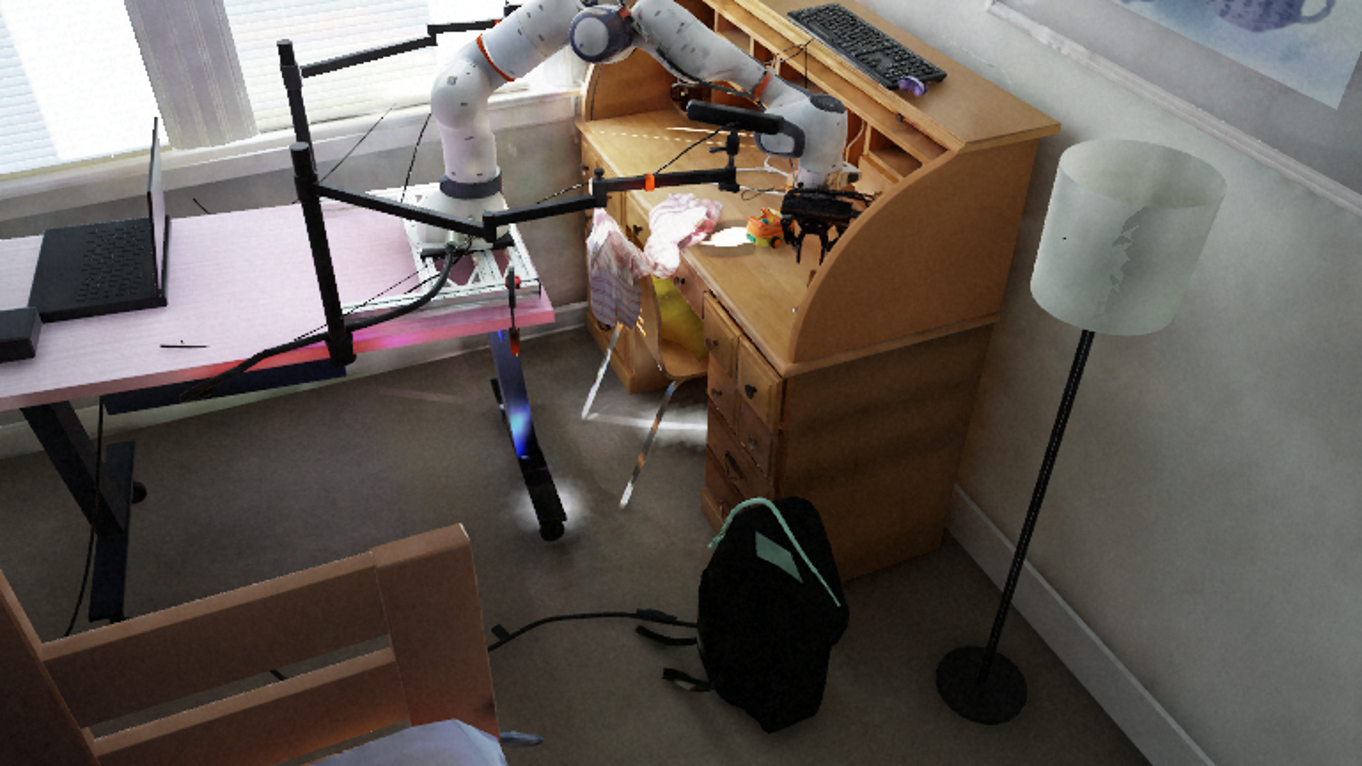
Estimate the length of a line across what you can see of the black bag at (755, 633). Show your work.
Real span: about 40.2 cm
Endpoints: (709, 691), (829, 542)
Span in pixels = sqrt((829 - 709)^2 + (691 - 542)^2) = 191 px
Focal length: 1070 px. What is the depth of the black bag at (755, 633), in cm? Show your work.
Depth = focal length * real span / span in pixels = 1070 * 40.2 / 191 = 225.2 cm
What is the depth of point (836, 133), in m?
2.009
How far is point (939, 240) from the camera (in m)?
2.063
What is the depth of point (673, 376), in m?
2.586
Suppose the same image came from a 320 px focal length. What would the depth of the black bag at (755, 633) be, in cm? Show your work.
Depth = focal length * real span / span in pixels = 320 * 40.2 / 191 = 67.4 cm
